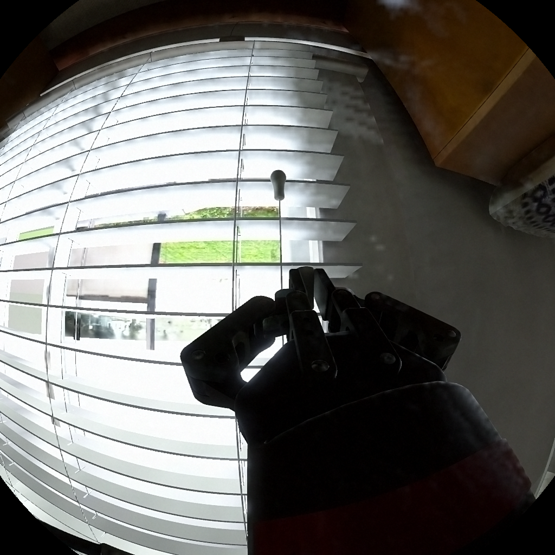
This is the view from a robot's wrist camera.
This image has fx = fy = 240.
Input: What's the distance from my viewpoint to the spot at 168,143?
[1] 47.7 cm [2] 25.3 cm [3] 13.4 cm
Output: 2
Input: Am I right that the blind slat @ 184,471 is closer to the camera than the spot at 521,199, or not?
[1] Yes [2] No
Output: 1
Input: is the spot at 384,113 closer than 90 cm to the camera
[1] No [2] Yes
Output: 2
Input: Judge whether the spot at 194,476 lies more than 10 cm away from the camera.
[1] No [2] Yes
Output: 2
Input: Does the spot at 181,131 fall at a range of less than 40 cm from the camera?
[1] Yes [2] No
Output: 1
